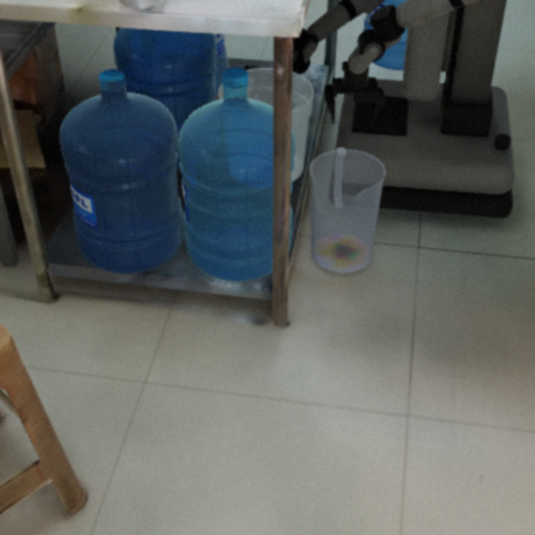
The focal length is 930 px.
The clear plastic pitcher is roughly 17cm across.
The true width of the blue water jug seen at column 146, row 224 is 25cm.
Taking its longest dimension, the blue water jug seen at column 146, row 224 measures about 44cm.
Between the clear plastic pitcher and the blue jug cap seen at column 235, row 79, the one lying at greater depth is the clear plastic pitcher.
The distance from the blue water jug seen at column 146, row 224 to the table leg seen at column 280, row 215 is 34cm.
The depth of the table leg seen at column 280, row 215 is 203cm.
